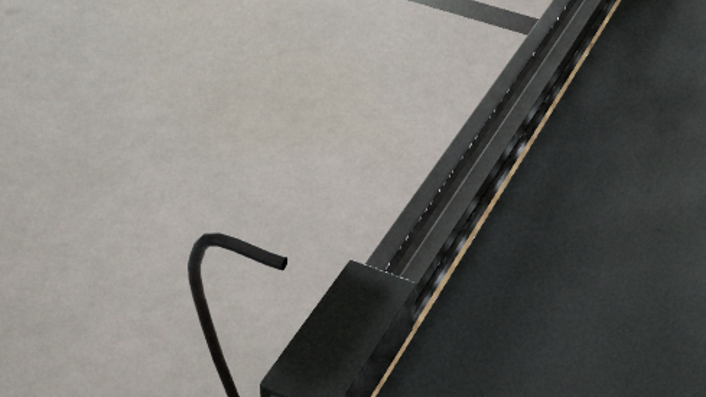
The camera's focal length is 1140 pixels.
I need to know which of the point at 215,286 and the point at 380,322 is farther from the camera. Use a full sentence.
Of the two, the point at 215,286 and the point at 380,322, the farther is the point at 215,286.

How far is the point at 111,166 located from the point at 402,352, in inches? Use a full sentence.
From the point at 111,166 to the point at 402,352 it is 55.4 inches.

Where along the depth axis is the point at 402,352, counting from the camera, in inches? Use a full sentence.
The distance from the camera to the point at 402,352 is 14.7 inches.

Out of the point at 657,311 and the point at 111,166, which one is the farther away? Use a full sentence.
In this photo, of the point at 657,311 and the point at 111,166, the more distant one is the point at 111,166.

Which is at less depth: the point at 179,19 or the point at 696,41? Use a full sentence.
Of the point at 179,19 and the point at 696,41, the camera is closer to the point at 696,41.

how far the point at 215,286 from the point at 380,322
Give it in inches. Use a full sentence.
The estimated distance from the point at 380,322 to the point at 215,286 is 47.6 inches.

